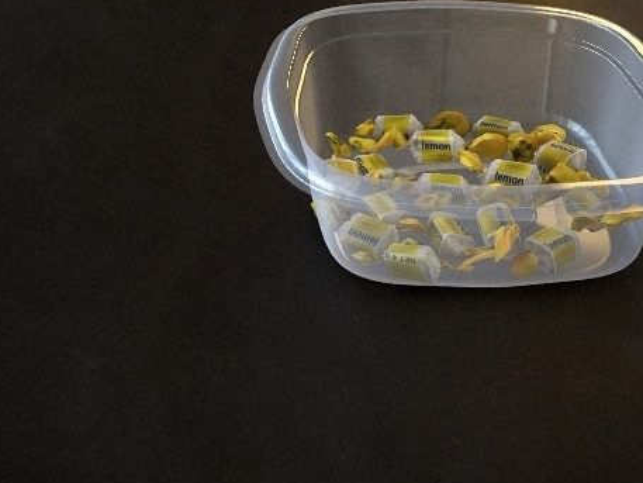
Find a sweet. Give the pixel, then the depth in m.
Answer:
[425, 149], 0.511 m

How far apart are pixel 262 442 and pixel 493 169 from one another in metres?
0.176

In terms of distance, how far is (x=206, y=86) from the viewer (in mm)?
586

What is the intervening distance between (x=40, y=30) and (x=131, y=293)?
255 mm

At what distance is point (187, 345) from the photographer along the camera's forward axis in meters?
0.417

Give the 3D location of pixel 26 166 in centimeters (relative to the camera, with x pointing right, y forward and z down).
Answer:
(-13.2, 52.1, -3.3)

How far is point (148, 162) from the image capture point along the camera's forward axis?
0.523m

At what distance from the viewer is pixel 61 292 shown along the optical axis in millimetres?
444

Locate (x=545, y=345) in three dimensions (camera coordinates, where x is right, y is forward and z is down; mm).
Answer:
(82, 415, 38)

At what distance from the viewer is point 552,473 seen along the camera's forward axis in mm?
363

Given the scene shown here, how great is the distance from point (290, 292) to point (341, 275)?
22 mm

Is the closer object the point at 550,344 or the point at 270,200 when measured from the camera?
the point at 550,344

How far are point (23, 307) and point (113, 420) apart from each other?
0.245 feet

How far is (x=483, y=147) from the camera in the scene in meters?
0.513

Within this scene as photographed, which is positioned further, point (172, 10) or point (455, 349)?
point (172, 10)

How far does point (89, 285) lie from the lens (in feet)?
1.467

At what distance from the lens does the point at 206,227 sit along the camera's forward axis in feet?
1.574

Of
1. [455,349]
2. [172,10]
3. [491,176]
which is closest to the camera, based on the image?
[455,349]
